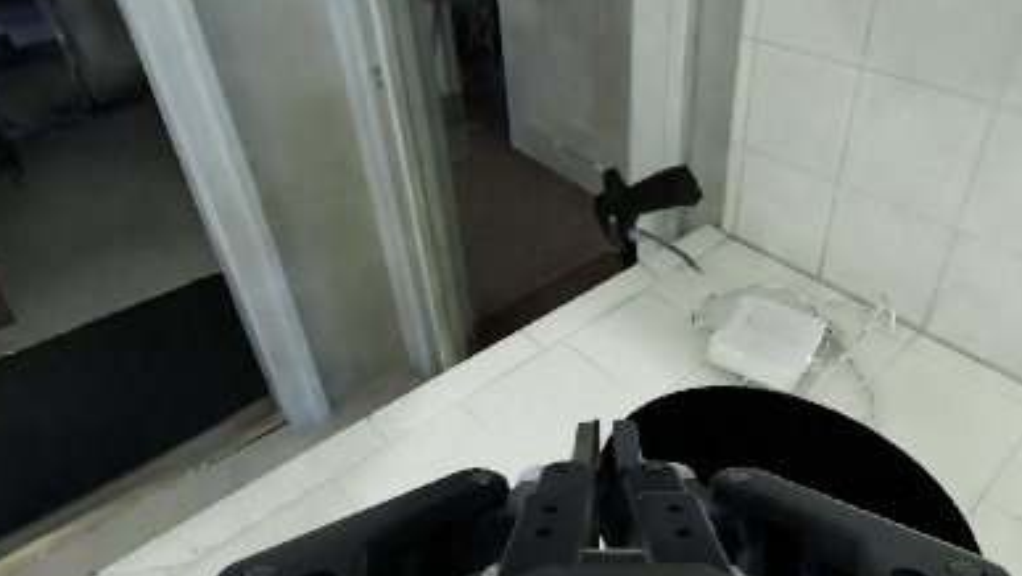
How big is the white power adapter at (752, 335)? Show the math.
Physical size ~ 7.9 cm
Edges: (721, 323), (810, 358)
Size in pixels = sqrt((810 - 721)**2 + (358 - 323)**2) = 96 px
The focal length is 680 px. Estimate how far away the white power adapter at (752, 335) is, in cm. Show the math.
Distance = focal length * physical size / size in pixels = 680 * 7.9 / 96 = 56.0 cm
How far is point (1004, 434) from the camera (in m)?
0.53
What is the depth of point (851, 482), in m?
0.21
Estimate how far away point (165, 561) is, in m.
0.46
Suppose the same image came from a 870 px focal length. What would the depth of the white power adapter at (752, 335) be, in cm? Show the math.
Distance = focal length * physical size / size in pixels = 870 * 7.9 / 96 = 71.6 cm
